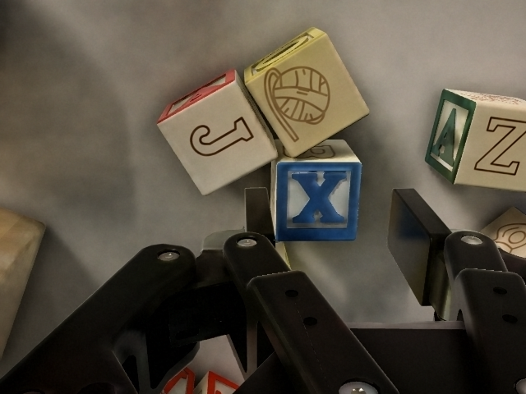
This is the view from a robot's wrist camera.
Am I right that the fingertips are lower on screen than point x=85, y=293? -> No.
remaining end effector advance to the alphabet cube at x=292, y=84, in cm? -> 1.1 centimetres.
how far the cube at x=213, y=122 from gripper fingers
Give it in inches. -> 1.9 inches.
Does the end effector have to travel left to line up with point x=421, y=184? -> No.
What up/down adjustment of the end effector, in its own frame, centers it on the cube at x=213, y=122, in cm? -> 3.0 centimetres up.
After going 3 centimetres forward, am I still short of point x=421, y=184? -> Yes.
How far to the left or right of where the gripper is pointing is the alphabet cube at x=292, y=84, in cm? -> 1.1 centimetres left.
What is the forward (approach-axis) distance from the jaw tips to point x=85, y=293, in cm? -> 4.0 centimetres.
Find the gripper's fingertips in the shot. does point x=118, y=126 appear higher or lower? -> Higher.
